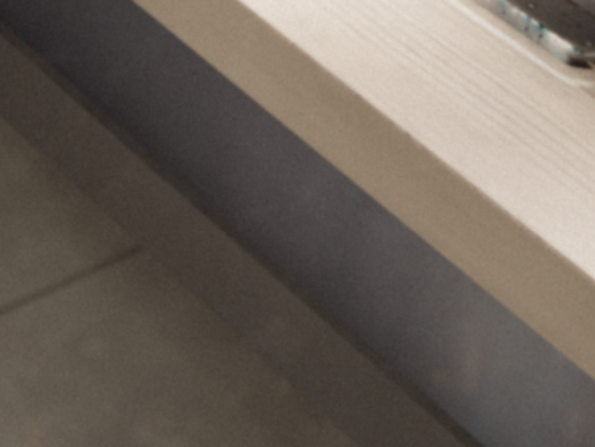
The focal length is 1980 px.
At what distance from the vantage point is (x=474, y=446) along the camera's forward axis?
140.4 centimetres

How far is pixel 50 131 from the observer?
165.5 cm

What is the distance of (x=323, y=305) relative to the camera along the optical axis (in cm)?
148.3

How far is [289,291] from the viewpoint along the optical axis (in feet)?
4.885

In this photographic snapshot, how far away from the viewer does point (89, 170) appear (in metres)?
1.632

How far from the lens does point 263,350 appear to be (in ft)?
5.052

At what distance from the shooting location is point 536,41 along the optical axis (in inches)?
23.30

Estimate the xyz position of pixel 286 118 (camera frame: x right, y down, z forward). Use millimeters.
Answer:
(-3, -31, 585)

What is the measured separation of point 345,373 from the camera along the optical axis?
58.01 inches

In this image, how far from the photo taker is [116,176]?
1605 mm
